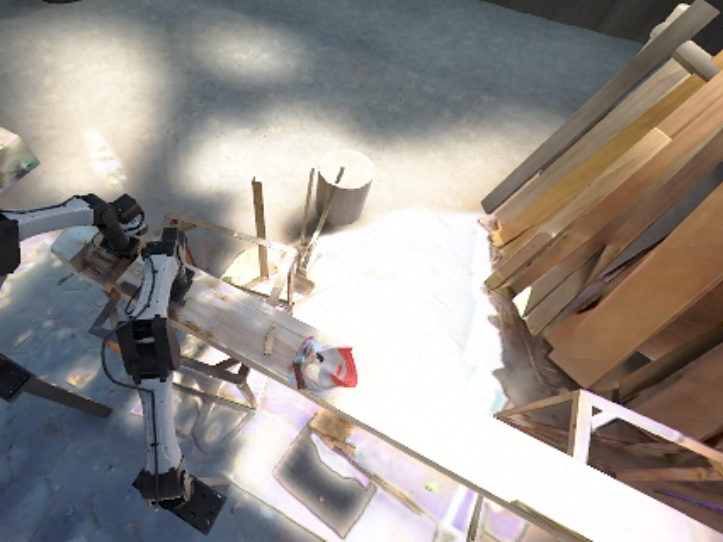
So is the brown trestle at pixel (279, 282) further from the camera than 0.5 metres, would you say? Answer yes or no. Yes
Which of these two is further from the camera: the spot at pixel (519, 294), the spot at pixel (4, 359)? The spot at pixel (519, 294)
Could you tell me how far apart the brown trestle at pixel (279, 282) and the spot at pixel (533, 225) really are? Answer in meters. 1.5 metres
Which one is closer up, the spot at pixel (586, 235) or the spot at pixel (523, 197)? The spot at pixel (586, 235)
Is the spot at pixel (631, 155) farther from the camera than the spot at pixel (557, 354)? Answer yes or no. No
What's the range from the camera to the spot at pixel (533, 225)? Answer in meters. 2.1 metres
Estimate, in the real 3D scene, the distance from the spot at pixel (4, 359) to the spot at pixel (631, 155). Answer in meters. 2.3 metres
